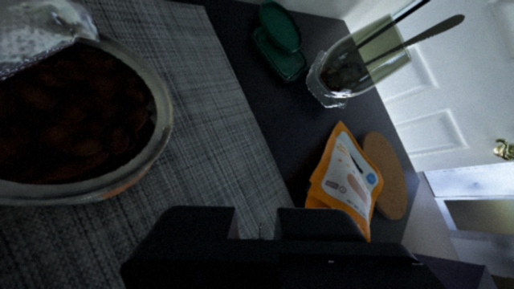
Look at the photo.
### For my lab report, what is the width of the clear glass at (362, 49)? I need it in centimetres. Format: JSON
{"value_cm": 8.0}

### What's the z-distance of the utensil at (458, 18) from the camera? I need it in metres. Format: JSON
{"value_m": 0.225}

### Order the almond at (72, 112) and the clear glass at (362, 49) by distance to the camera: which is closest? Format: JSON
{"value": "almond"}

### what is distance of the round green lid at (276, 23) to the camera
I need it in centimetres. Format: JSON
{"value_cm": 28.3}

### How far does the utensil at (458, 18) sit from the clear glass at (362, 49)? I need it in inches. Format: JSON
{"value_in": 4.8}

